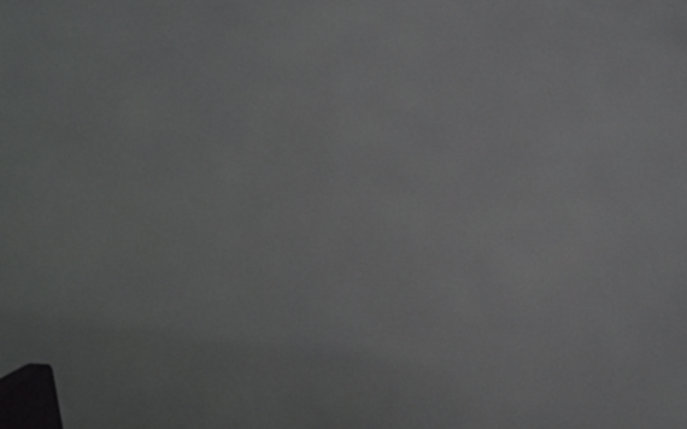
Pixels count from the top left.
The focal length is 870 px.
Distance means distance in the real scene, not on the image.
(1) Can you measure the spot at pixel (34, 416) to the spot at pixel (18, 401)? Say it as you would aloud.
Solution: six millimetres
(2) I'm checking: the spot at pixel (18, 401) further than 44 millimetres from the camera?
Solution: yes
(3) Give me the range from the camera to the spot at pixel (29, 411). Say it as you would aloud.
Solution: one hundred ten millimetres
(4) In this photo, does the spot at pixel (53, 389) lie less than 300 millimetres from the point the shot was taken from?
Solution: yes
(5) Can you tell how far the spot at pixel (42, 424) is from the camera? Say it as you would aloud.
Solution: one hundred fourteen millimetres
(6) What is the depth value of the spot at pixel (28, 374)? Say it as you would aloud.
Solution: one hundred ten millimetres
